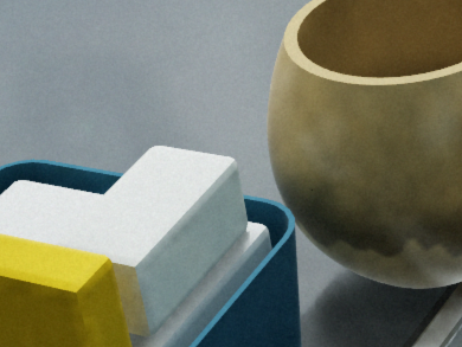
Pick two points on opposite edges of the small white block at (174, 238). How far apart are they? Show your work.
Actual size ≈ 4.1 cm
Edges: (117, 181), (208, 272)
Size in pixels = √((208 - 117)² + (272 - 181)²) = 129 px
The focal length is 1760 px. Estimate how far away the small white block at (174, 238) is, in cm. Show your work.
Depth = focal length · actual size / size in pixels = 1760 · 4.1 / 129 = 55.9 cm
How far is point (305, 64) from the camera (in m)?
0.579
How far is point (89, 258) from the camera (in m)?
0.507
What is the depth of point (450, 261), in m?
0.588
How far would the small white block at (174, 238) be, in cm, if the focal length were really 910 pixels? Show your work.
Depth = focal length · actual size / size in pixels = 910 · 4.1 / 129 = 28.9 cm
